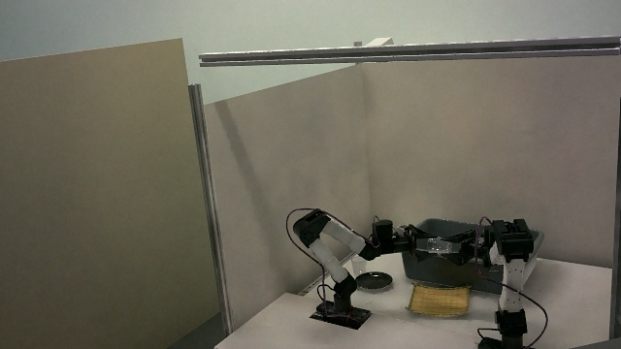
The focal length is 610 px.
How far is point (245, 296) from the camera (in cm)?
222.0
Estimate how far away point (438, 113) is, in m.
2.671
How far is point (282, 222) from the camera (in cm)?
238.7
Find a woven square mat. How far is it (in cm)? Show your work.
Location: (429, 305)
Edge pixels: (410, 298), (469, 300)
Size in the image = √((469 − 410)² + (300 − 298)²) = 59 px
Physical size ≈ 21.6 cm
Distance from the camera = focal length × physical size / size in the image = 610 × 21.6 / 59 = 223.3 cm
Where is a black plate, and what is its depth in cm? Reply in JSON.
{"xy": [370, 278], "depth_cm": 250.7}
